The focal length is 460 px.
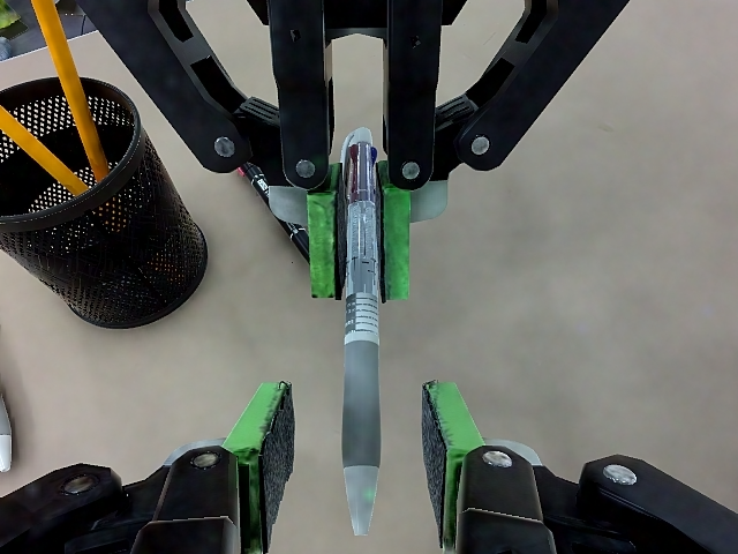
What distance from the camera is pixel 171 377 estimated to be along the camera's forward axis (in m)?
0.241

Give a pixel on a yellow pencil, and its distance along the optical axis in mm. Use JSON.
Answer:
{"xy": [76, 186], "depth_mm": 222}

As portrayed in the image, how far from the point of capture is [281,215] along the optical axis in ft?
0.440

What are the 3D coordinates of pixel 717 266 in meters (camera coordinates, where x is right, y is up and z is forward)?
(0.208, 0.007, 0.277)

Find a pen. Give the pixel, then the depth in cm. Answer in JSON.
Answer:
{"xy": [358, 485], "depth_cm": 11.9}

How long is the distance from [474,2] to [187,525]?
46.8 cm

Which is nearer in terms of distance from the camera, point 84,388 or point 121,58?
point 121,58

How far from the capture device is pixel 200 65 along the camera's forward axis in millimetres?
127

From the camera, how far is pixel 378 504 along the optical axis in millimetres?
211

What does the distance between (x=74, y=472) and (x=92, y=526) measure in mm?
12

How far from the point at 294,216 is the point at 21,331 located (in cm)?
21.2

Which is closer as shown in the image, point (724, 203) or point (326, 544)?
point (326, 544)

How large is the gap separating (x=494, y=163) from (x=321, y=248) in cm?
5.3

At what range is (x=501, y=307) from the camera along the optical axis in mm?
262

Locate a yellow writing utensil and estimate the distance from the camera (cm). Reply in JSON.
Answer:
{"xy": [73, 80], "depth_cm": 20.2}

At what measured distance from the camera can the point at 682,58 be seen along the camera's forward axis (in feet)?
1.237

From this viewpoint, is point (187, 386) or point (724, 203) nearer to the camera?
point (187, 386)

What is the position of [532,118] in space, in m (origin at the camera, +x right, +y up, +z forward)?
(0.041, 0.039, 0.115)

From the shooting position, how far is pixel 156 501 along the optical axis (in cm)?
7.8

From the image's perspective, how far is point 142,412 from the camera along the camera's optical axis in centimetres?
23.2
